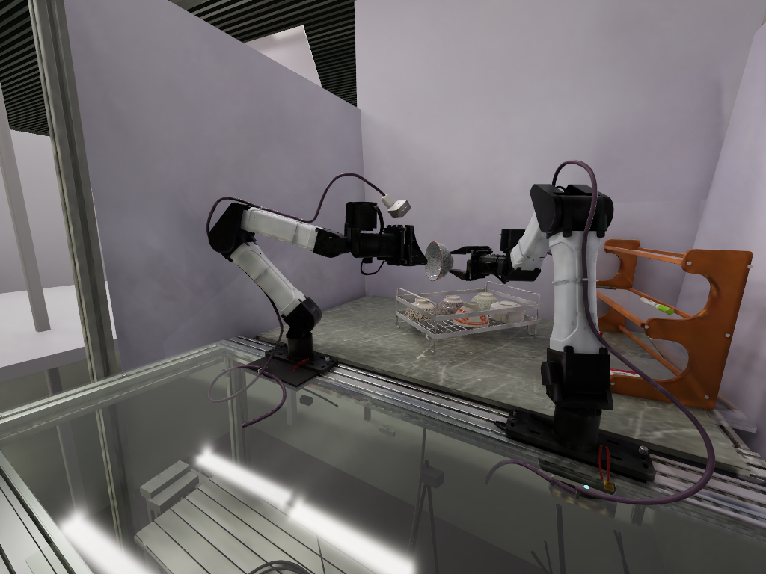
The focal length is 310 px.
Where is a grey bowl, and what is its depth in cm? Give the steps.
Position in the image: (440, 261)
Opposite edges: (439, 243), (439, 279)
Apparent size = 279 - 243 = 36 px
Actual size ≈ 10.3 cm
Depth = focal length × actual size / apparent size = 310 × 10.3 / 36 = 88.7 cm
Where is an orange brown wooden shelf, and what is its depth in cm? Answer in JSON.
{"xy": [711, 350], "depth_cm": 60.6}
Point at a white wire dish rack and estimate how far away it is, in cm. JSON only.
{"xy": [399, 298], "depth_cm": 105.3}
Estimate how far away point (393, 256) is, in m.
0.779
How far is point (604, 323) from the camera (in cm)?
108.2
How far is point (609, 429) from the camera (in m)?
0.560
